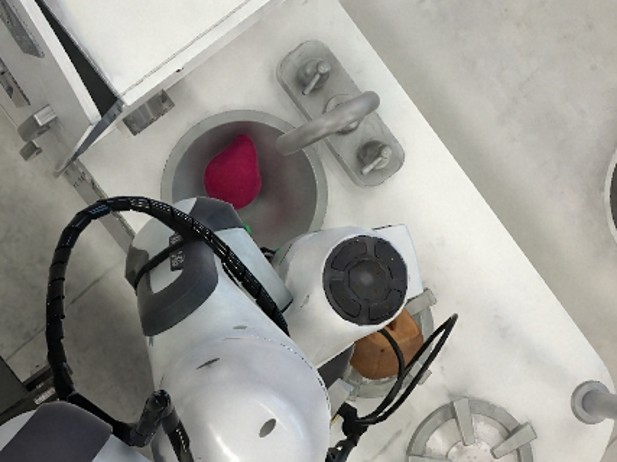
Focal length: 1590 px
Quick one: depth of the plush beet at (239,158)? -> approx. 1.56 m
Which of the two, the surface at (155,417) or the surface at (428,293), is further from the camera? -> the surface at (428,293)
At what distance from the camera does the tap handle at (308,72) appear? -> approx. 1.53 m
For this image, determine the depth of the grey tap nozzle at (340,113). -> approx. 1.41 m
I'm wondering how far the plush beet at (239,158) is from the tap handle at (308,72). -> approx. 0.11 m
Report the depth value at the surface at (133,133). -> approx. 1.40 m
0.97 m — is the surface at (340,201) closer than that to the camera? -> no
